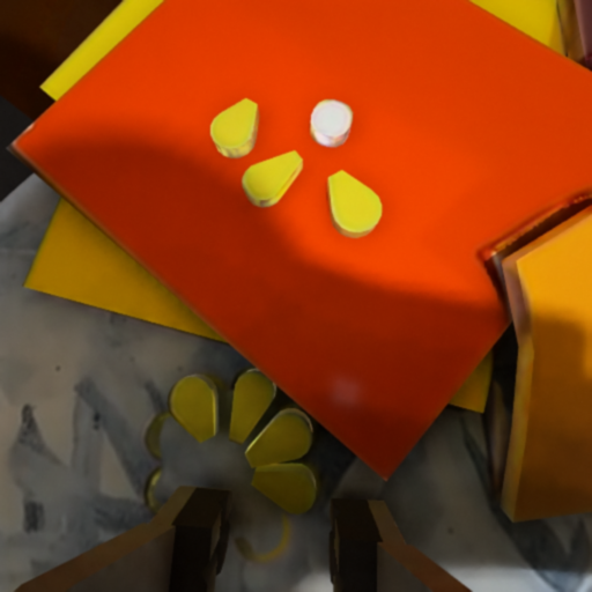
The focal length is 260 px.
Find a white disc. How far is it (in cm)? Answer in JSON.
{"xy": [326, 132], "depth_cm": 7.2}
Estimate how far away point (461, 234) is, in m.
0.071
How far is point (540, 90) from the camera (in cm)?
7.6
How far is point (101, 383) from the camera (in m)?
0.082
